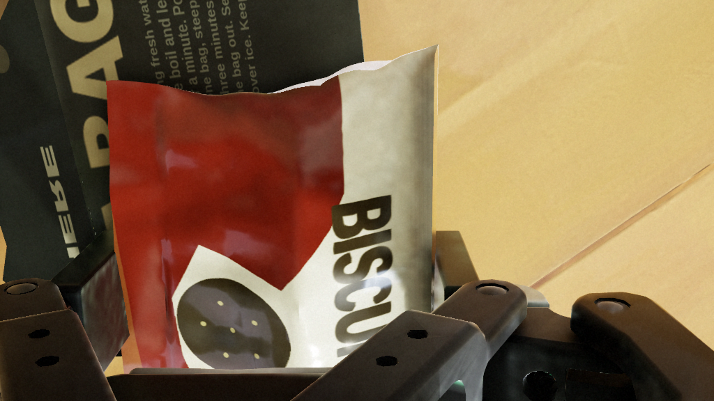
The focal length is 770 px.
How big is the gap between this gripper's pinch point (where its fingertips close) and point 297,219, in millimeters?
42

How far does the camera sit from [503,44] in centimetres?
26.2

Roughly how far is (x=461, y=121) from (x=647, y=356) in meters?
0.169

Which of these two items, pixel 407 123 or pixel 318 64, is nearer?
pixel 407 123

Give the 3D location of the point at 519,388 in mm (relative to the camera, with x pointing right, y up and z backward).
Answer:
(27, -31, -128)

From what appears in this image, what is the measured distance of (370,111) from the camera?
0.475 feet

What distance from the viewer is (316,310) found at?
0.498ft

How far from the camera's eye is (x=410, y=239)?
0.515ft

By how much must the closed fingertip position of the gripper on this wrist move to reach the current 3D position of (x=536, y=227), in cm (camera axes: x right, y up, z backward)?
(8.3, 0.5, -10.3)

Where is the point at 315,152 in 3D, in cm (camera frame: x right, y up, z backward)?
(-0.8, 0.9, -14.2)

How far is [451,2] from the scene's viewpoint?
10.02 inches

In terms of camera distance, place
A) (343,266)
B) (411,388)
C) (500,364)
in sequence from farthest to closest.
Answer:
(343,266)
(500,364)
(411,388)

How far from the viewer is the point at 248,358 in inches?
6.38

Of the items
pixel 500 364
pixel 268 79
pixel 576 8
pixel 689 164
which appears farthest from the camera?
pixel 689 164

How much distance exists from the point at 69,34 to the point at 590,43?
17.7 cm

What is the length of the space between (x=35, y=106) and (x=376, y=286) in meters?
0.084

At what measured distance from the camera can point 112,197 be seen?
0.153 meters

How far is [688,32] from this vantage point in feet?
0.894

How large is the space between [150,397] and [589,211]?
221 mm

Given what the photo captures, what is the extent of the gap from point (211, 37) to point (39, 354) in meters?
0.088

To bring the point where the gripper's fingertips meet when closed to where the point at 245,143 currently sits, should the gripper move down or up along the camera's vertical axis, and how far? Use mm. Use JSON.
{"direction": "up", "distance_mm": 26}

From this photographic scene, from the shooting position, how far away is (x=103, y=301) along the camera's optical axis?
0.152 metres

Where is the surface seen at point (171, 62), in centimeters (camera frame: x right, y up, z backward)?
(-4.0, 3.0, -16.8)

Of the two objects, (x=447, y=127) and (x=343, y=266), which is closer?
(x=343, y=266)

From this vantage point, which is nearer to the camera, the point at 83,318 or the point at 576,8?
the point at 83,318

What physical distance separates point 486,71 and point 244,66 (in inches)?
4.63

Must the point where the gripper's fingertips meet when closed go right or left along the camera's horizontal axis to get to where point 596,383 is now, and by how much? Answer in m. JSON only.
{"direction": "right", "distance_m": 0.055}
